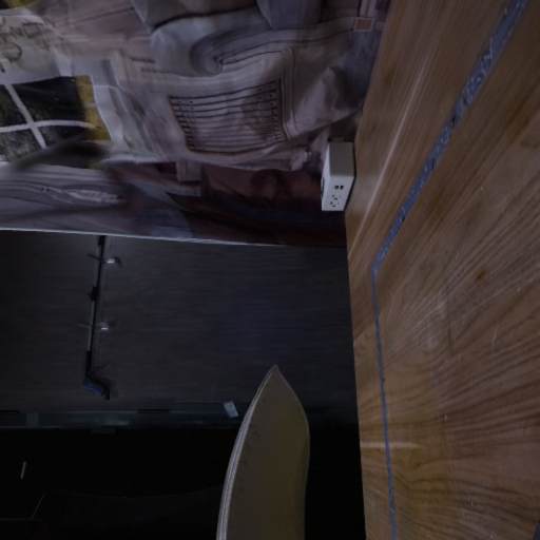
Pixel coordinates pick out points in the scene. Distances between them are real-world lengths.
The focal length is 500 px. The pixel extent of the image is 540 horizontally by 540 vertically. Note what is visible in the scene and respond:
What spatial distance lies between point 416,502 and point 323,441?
155.2 centimetres

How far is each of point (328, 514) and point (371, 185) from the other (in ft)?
5.220

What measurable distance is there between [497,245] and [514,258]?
0.98 inches

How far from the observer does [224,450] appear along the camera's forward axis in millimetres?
2002

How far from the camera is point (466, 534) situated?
39.2cm

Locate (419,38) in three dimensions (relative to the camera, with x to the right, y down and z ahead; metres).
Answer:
(0.150, -0.233, 0.502)

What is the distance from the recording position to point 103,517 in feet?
0.738

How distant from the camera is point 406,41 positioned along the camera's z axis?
54.8 cm

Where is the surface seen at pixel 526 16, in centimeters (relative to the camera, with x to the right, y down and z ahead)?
(15.1, -14.9, 29.3)

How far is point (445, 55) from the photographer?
428mm

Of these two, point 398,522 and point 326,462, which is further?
point 326,462

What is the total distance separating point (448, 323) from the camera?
16.81 inches

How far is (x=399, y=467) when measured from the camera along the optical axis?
1.968ft

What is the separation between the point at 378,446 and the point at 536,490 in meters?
0.449

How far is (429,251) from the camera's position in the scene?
476 millimetres

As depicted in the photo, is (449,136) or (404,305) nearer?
(449,136)

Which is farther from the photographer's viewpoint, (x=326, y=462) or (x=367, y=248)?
(x=326, y=462)
